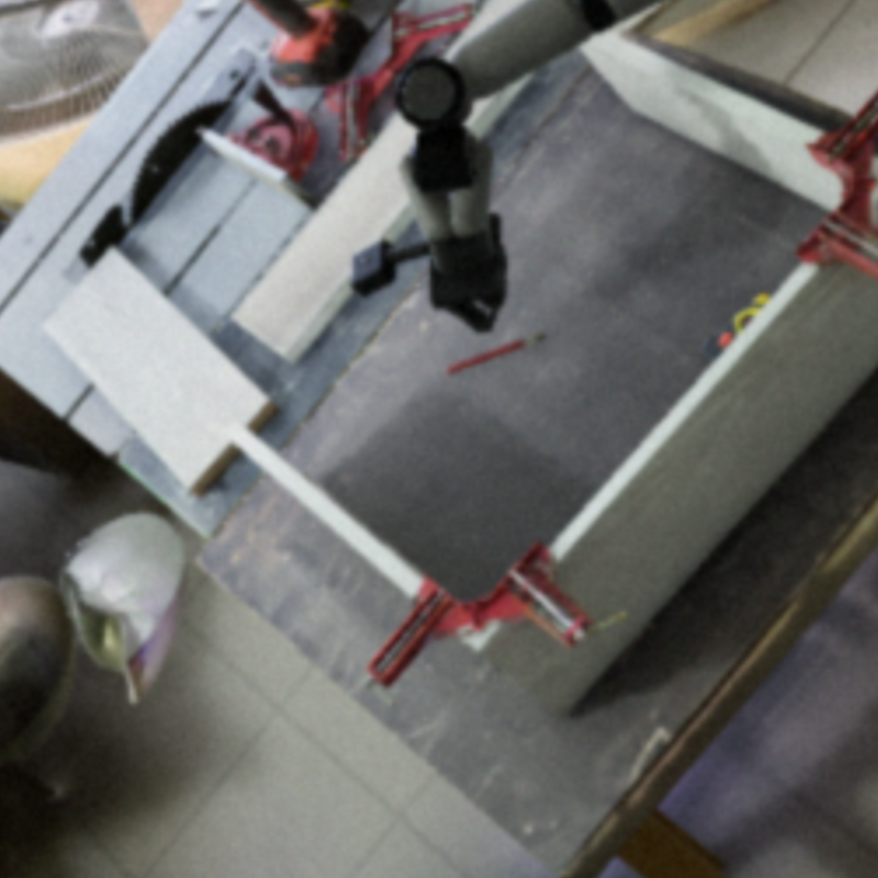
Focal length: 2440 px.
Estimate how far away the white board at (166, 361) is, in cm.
275.8
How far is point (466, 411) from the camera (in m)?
2.416
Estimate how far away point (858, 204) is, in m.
2.017
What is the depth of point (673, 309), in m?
2.293
